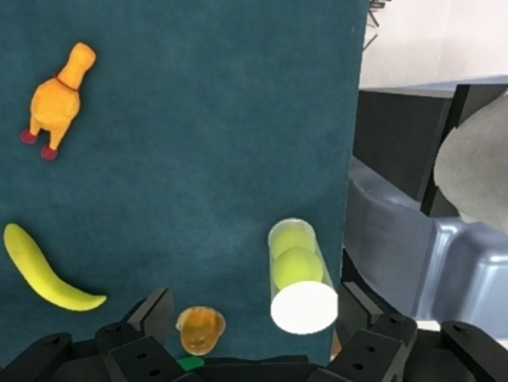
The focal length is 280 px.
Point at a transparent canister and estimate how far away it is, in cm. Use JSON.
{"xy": [294, 259], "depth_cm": 31.9}
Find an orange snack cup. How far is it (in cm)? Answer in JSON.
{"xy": [195, 341], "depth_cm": 47.5}
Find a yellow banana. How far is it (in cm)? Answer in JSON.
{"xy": [21, 245], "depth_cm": 41.4}
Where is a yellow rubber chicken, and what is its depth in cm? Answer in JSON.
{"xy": [60, 96], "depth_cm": 31.7}
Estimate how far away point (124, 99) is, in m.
0.347
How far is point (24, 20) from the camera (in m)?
0.308
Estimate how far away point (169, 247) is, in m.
0.450
